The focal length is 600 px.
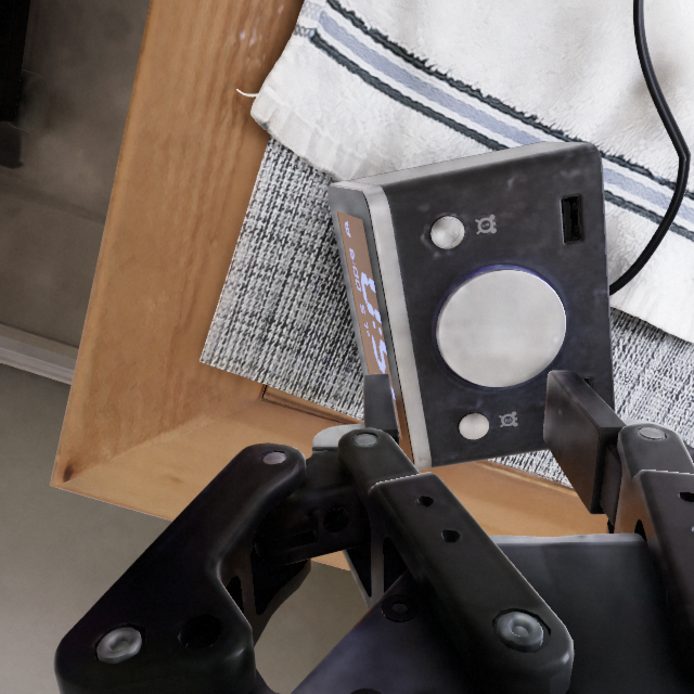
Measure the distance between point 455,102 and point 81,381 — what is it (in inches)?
7.78

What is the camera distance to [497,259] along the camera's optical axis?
18.2 cm

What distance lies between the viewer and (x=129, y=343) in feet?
0.87

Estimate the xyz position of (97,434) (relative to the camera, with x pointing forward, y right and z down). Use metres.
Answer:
(0.278, -0.115, 0.040)

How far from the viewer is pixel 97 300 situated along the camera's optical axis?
260mm

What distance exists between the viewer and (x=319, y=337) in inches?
10.28

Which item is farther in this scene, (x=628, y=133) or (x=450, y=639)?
(x=628, y=133)

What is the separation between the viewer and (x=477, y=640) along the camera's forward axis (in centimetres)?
6.9

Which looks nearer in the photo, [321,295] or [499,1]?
[499,1]

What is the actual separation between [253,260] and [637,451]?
174mm

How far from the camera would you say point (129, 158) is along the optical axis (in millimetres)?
241

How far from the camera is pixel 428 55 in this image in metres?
0.22

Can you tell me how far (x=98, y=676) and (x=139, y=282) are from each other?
0.20 m

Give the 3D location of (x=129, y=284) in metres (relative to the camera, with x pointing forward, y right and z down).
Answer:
(0.256, -0.092, -0.026)

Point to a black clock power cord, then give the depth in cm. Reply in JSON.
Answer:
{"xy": [673, 131], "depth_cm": 20.2}

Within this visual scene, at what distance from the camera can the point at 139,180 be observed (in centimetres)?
24.3

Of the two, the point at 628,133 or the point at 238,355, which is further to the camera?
the point at 238,355

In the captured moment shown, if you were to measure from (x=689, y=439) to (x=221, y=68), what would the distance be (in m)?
0.26
